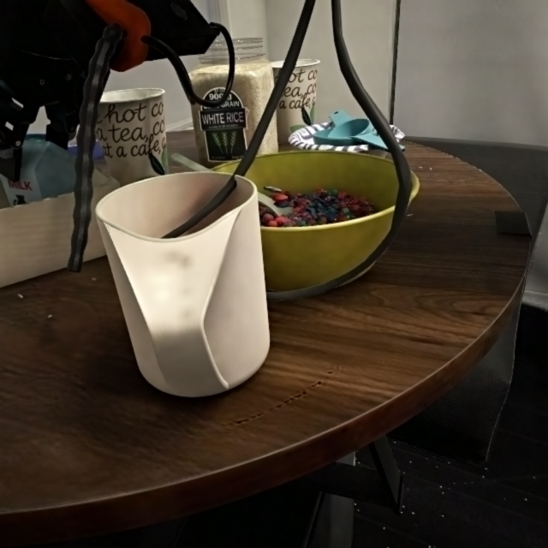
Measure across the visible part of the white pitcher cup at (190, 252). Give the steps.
Physical size ≈ 12.5 cm
Opposite edges: (168, 174), (229, 389)
Size in the image = √((229 − 168)² + (389 − 174)²) = 223 px
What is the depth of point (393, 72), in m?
1.898
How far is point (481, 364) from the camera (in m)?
1.231
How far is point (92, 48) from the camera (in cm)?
27.9
